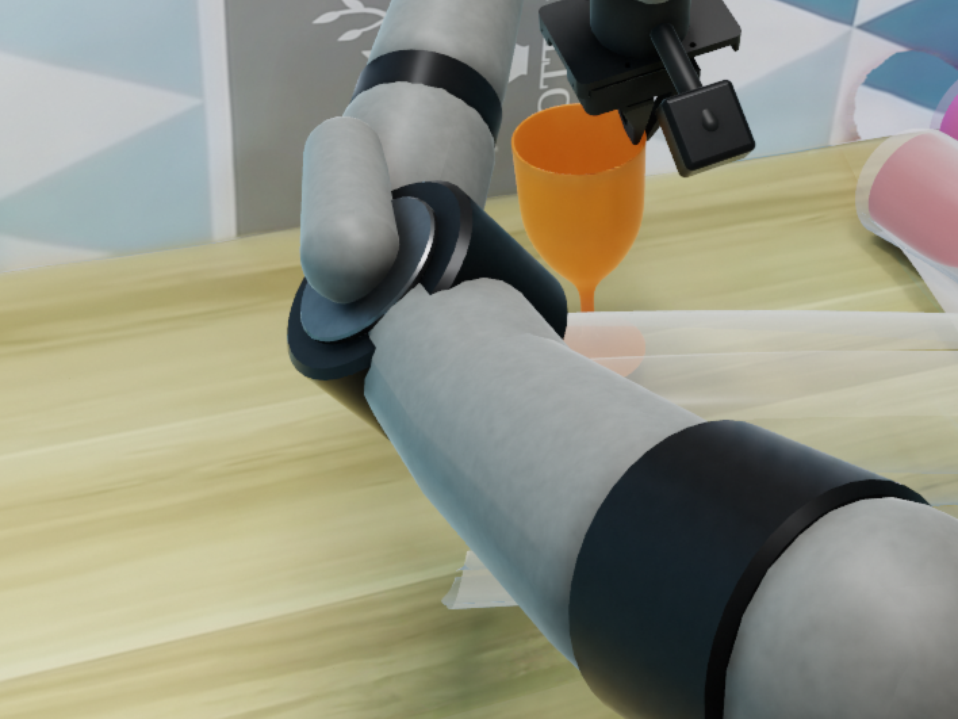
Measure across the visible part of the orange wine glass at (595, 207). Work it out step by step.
Actual size ≈ 7.7 cm
Opposite edges: (519, 207), (644, 207)
Apparent size = 644 − 519 = 125 px
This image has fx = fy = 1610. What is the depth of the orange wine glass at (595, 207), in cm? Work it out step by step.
Distance from the camera = focal length × actual size ÷ apparent size = 1610 × 7.7 ÷ 125 = 99.2 cm
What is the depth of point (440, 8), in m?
0.69
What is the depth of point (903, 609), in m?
0.36
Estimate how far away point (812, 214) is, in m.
1.27
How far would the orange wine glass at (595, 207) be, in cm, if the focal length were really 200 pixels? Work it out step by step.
Distance from the camera = focal length × actual size ÷ apparent size = 200 × 7.7 ÷ 125 = 12.3 cm
